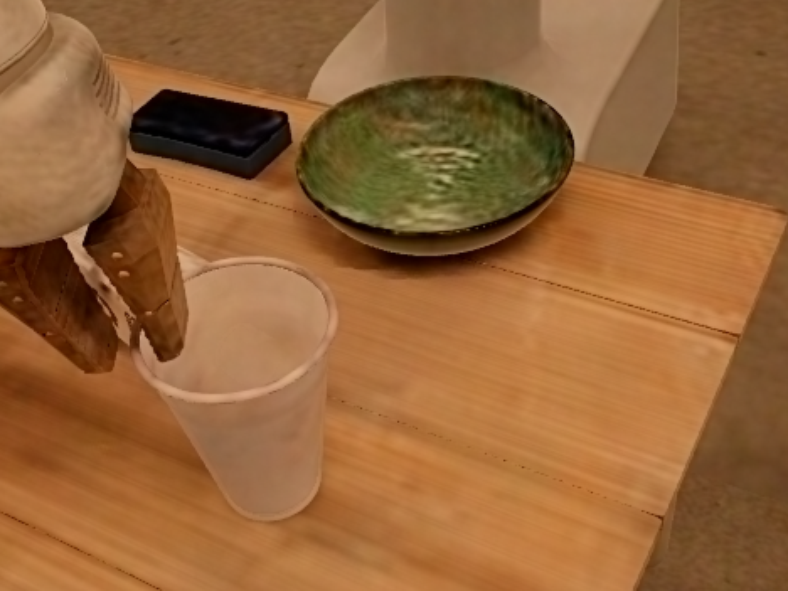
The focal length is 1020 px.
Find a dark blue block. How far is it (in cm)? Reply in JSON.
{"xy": [243, 137], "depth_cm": 81.0}
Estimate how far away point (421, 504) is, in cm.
56.9
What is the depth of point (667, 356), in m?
0.64
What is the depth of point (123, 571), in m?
0.55
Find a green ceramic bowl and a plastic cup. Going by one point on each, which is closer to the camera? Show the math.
Green ceramic bowl: pixel (413, 165), depth: about 80.0 cm
Plastic cup: pixel (253, 335), depth: about 56.4 cm
Compare the depths: 56.4 < 80.0
Closer: plastic cup
